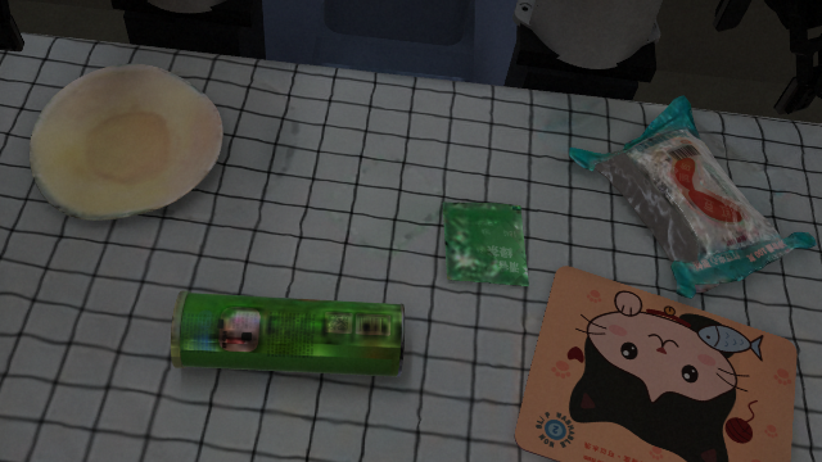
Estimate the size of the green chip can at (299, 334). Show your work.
Real size ~ 19.7 cm
Edge pixels: (181, 329), (404, 340)
Size in the image = sqrt((404 - 181)**2 + (340 - 329)**2) = 223 px
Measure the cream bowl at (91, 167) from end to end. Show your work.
Real size ~ 20.5 cm
Edge pixels: (30, 171), (217, 109)
Size in the image = sqrt((217 - 30)**2 + (171 - 109)**2) = 197 px
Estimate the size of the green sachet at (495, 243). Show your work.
Real size ~ 8.4 cm
Edge pixels: (445, 243), (523, 243)
Size in the image = 523 - 445 = 78 px
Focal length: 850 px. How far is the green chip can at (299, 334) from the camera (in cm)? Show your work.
Depth = focal length * real size / size in the image = 850 * 19.7 / 223 = 75.1 cm
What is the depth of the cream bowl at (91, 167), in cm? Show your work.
Depth = focal length * real size / size in the image = 850 * 20.5 / 197 = 88.5 cm
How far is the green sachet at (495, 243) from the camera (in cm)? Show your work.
Depth = focal length * real size / size in the image = 850 * 8.4 / 78 = 91.5 cm
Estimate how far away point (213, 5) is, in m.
1.021
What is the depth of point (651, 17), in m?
1.020
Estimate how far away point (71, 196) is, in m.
0.874
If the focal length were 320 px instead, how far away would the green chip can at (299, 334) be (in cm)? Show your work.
Depth = focal length * real size / size in the image = 320 * 19.7 / 223 = 28.3 cm
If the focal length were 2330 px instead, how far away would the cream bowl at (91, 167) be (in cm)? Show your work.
Depth = focal length * real size / size in the image = 2330 * 20.5 / 197 = 242.5 cm
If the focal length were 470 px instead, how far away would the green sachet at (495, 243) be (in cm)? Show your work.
Depth = focal length * real size / size in the image = 470 * 8.4 / 78 = 50.6 cm
